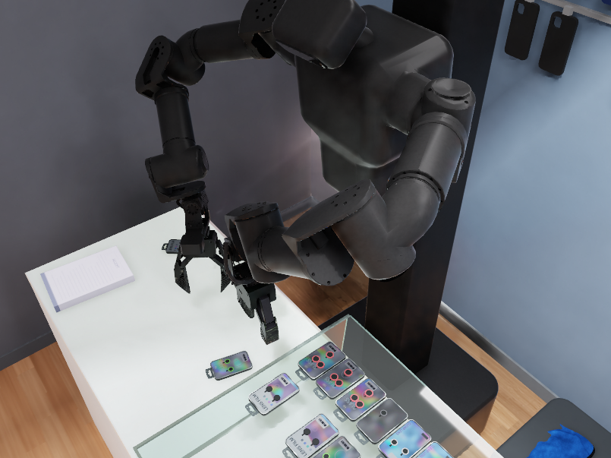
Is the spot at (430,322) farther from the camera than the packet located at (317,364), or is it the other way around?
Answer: The spot at (430,322).
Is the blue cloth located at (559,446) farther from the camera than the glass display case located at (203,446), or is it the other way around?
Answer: The blue cloth.
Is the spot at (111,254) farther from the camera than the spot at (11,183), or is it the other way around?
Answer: The spot at (11,183).
